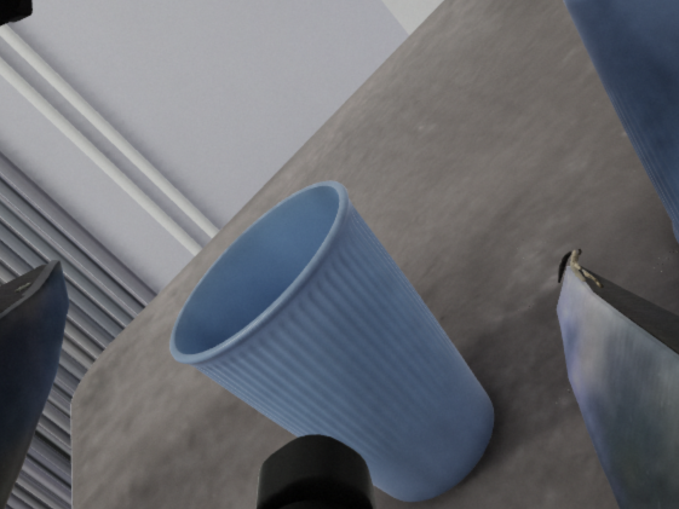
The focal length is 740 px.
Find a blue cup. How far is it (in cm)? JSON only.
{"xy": [384, 358], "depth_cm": 24.1}
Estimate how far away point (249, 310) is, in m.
0.296
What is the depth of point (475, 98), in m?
0.522
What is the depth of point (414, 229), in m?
0.443
